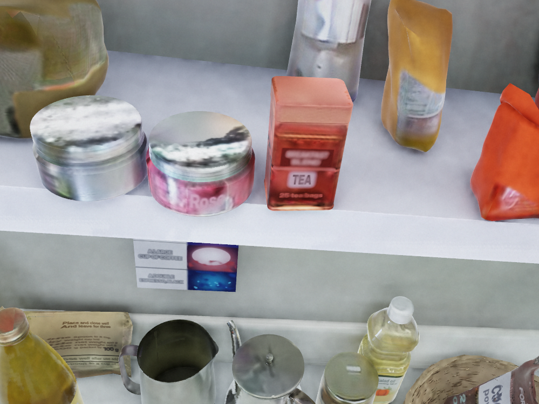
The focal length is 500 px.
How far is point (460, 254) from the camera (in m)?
0.37
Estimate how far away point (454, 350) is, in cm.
78.4
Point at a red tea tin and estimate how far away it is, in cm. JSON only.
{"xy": [300, 108], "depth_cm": 28.0}
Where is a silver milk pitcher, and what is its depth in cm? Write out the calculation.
Location: (165, 349)
Endpoints: (118, 361), (213, 361)
Span in the image = 213 - 118 = 95 px
Physical span ≈ 12.6 cm
Depth = focal length × physical span / span in the image = 500 × 12.6 / 95 = 66.3 cm
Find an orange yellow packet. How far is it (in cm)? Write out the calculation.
Location: (421, 25)
Endpoints: (407, 147), (422, 1)
Span in the image = √((422 - 407)² + (147 - 1)²) = 147 px
Physical span ≈ 10.8 cm
Depth = focal length × physical span / span in the image = 500 × 10.8 / 147 = 36.7 cm
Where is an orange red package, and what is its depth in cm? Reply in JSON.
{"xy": [526, 175], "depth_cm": 32.6}
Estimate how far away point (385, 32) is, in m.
0.47
